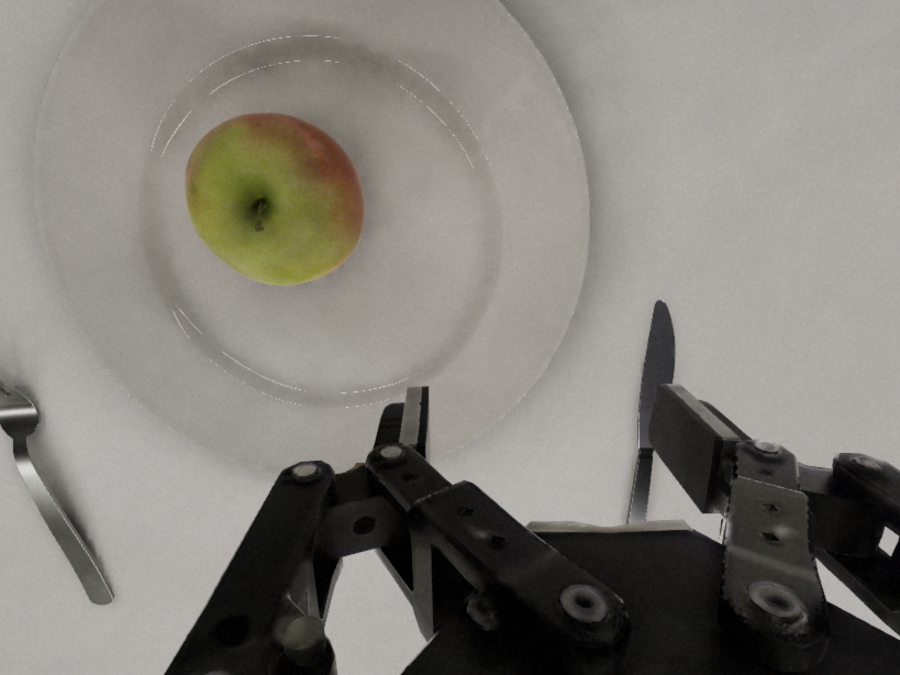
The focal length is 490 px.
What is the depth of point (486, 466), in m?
0.298
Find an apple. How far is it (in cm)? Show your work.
Location: (244, 167)
Edge pixels: (185, 198), (363, 198)
Apparent size = 363 - 185 = 178 px
Real size: about 6.5 cm
Distance from the camera = focal length * real size / apparent size = 490 * 6.5 / 178 = 17.9 cm
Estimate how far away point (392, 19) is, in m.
0.206
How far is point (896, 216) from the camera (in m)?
0.252
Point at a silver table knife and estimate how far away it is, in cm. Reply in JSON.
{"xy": [656, 351], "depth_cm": 27.3}
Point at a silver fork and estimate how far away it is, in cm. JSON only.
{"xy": [24, 419], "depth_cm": 28.5}
